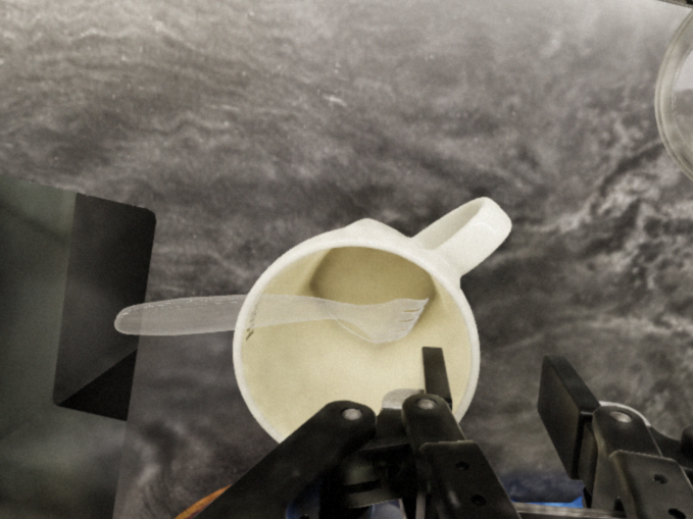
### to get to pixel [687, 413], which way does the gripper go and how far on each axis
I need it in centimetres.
Pixel [687, 413] is 14.5 cm right, 8.1 cm down and 12.3 cm forward.

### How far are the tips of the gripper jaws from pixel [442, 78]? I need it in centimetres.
Estimated at 17.0 cm.

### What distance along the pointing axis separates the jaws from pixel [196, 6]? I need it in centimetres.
Pixel [196, 6] is 12.1 cm ahead.

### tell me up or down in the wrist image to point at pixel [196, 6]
Camera frame says up.

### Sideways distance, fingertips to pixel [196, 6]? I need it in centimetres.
Around 14.5 cm left.

